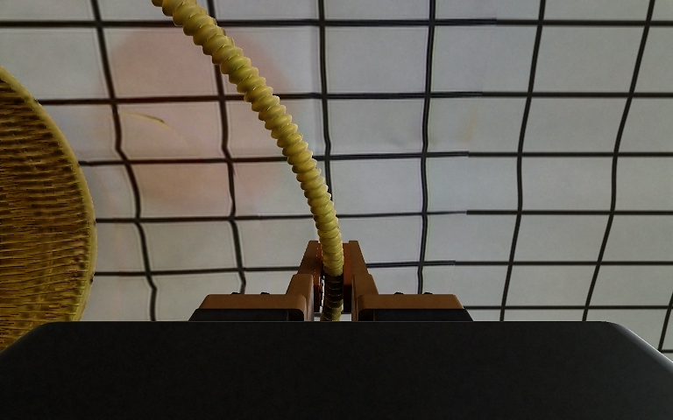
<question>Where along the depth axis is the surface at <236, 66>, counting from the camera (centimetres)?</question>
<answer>Roughly 8.7 cm from the viewpoint.</answer>
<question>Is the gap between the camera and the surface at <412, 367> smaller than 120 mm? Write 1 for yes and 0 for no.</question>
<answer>1</answer>
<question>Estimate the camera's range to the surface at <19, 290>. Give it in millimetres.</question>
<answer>Around 234 mm.</answer>
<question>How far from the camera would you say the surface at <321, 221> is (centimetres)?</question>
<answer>10.7 cm, roughly.</answer>
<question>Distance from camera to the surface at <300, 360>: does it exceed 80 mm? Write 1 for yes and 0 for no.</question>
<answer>0</answer>
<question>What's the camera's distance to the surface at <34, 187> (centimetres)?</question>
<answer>The surface at <34, 187> sits about 23.3 cm away.</answer>
